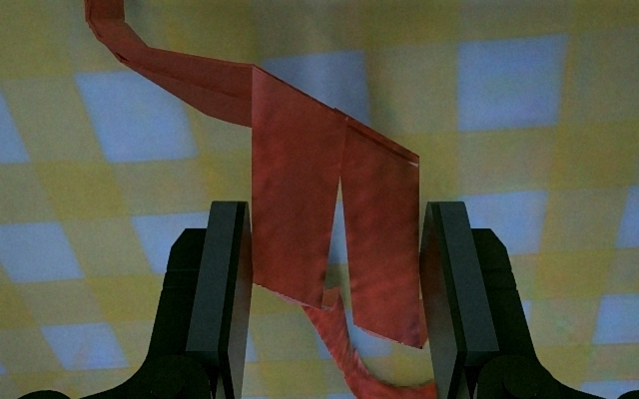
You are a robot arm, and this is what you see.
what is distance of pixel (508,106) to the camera 7.9 inches.
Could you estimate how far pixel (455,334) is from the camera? 4.4 inches.
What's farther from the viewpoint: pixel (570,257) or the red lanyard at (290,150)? Pixel (570,257).
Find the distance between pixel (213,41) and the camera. 7.5 inches.
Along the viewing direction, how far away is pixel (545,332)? 10.7 inches.
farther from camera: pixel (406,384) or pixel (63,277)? Pixel (406,384).
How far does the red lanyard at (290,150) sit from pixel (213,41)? 2.9 inches.
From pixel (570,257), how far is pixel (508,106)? 2.8 inches.
